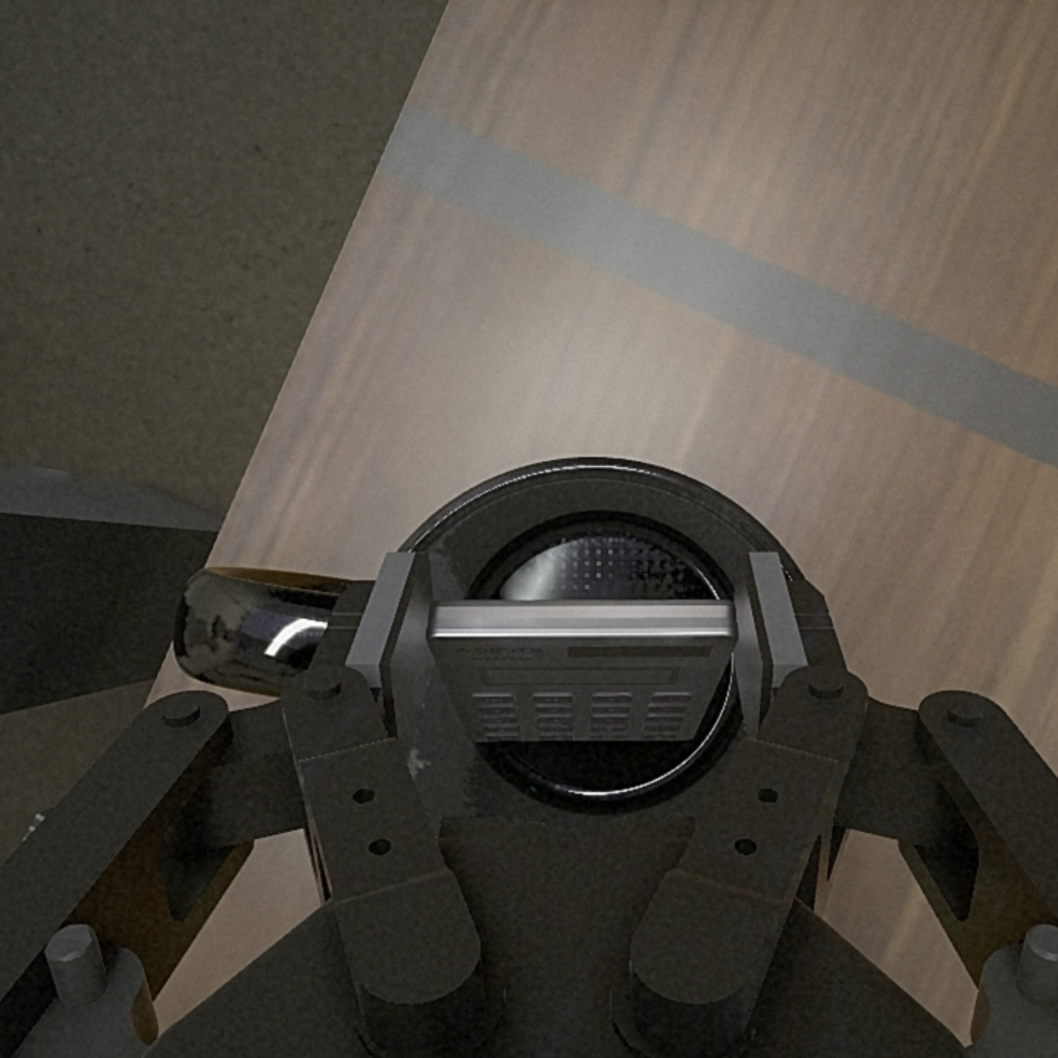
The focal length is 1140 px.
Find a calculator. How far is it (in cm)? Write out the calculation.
Position in the image: (635, 689)
Endpoints: (439, 670), (724, 670)
Size in pixels = 724 - 439 = 285 px
True size ≈ 5.4 cm
Distance = focal length · true size / size in pixels = 1140 · 5.4 / 285 = 21.6 cm
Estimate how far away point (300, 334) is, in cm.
119.2
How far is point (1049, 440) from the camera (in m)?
0.317
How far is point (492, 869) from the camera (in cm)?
13.1
